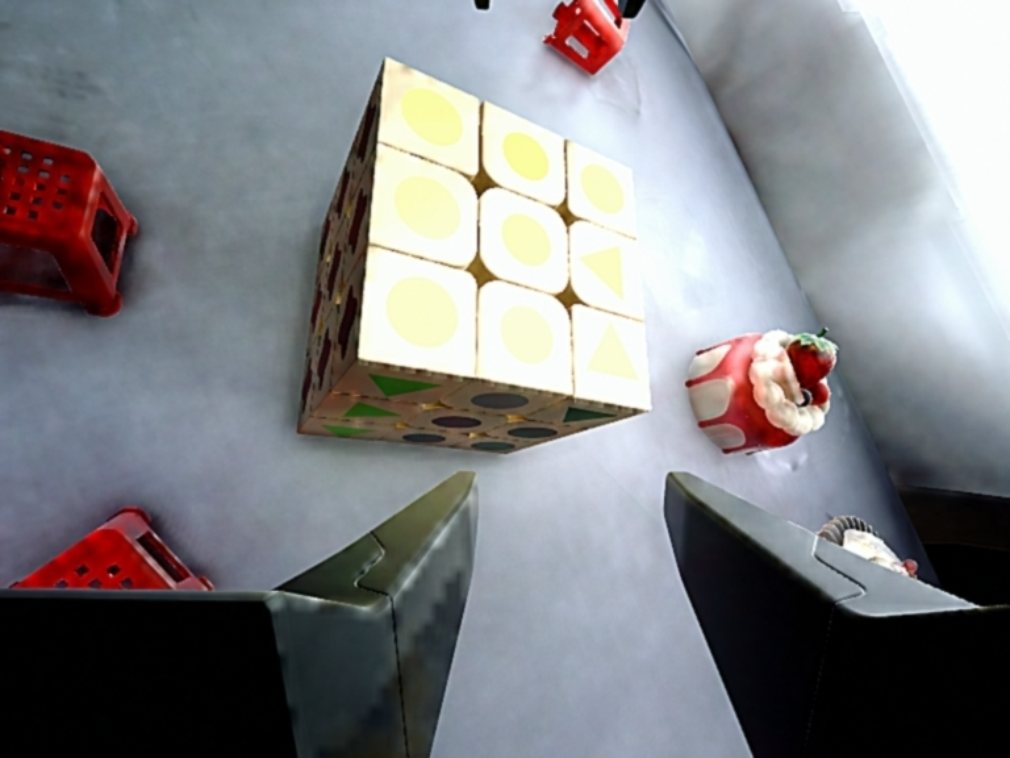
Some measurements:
The true width of the puzzle cube near [462, 308] is 111 mm.
The real-world distance between the red toy stool near [146, 571] and the puzzle cube near [462, 308] is approximately 99 mm.
